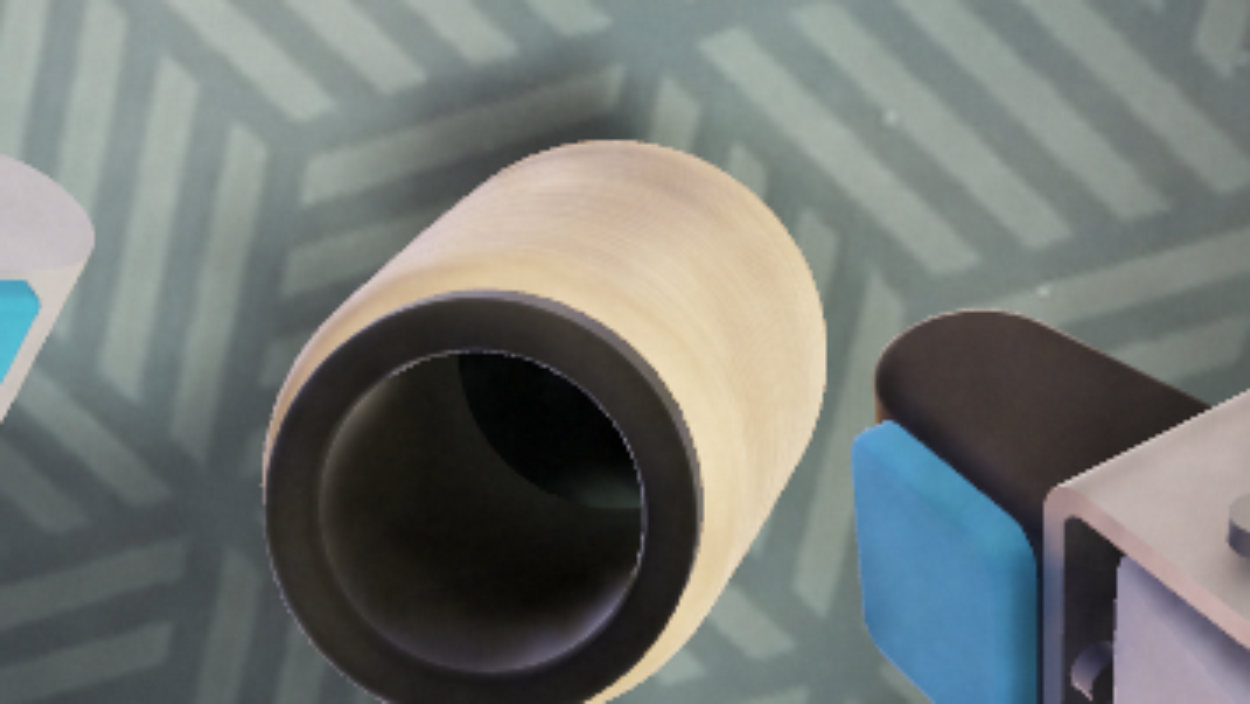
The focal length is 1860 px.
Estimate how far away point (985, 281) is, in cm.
23.4
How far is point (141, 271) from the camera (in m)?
0.239
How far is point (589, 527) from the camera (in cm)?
21.9
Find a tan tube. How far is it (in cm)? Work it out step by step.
Pixel: (456, 618)
Endpoints: (381, 269), (714, 602)
Size in pixels = sqrt((714 - 381)**2 + (602 - 269)**2) = 471 px
Actual size ~ 3.5 cm
Distance = focal length * actual size / size in pixels = 1860 * 3.5 / 471 = 13.8 cm
